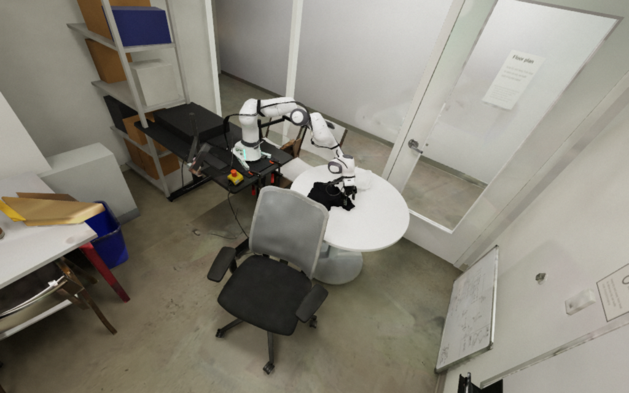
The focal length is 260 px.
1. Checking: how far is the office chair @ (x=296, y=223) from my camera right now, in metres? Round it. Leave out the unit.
1.5
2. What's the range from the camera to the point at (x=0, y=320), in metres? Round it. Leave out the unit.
1.0
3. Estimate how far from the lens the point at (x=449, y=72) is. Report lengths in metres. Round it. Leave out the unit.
1.8
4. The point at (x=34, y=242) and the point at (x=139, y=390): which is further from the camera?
point at (x=139, y=390)
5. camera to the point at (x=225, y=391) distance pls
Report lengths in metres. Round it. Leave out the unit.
1.5
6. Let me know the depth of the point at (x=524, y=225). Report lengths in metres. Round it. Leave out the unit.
1.8
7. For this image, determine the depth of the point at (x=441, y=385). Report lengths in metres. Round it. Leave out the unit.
1.7
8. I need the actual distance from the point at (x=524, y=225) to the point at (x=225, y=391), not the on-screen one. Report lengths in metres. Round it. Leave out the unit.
2.2
